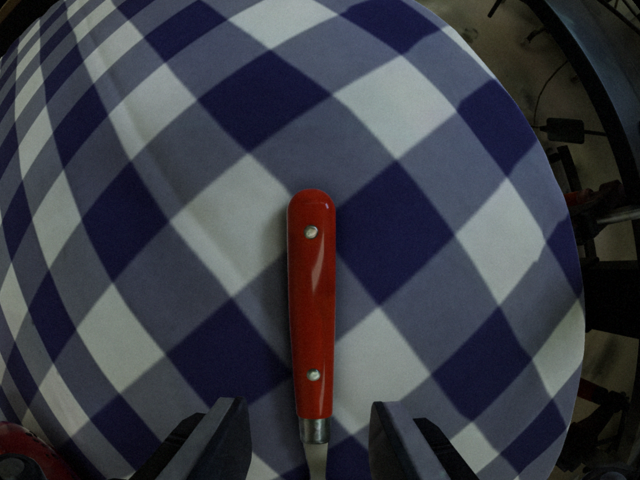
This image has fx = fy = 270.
1. Does the spoon at (306, 316) appear closer to the camera than the spot at (587, 164) in this picture? (yes/no)
Yes.
2. Find the depth of the spot at (83, 132). (Unit: centimetres) Number only.
10.8
3. what depth is the spot at (514, 350) at
(Unit: centimetres) Number only.
9.9
